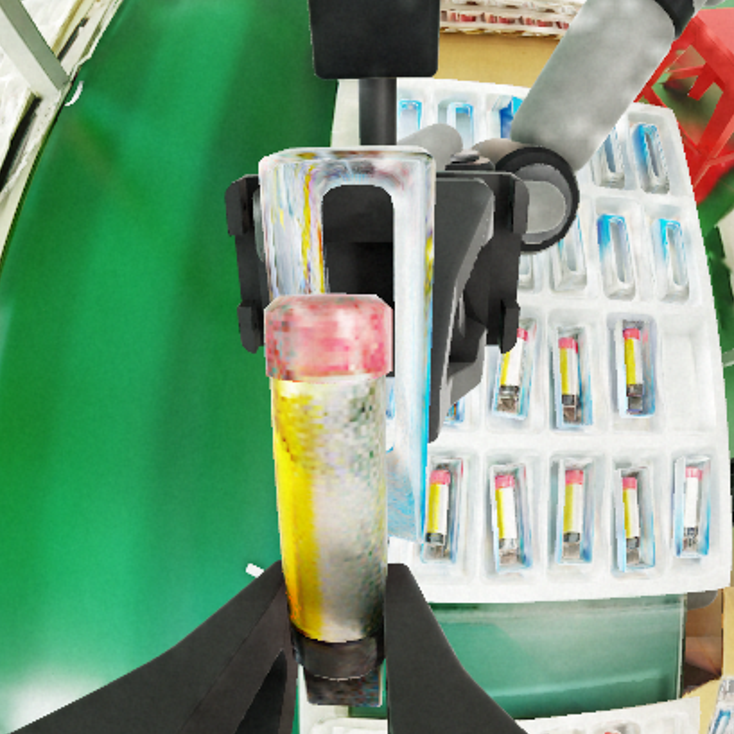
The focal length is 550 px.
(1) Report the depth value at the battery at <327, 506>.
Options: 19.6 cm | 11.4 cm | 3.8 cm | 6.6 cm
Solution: 6.6 cm
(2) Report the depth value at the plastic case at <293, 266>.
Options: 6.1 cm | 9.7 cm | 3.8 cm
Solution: 9.7 cm
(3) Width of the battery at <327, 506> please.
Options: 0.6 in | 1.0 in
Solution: 0.6 in
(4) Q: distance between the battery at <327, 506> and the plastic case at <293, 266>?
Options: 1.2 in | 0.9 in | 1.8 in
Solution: 1.8 in
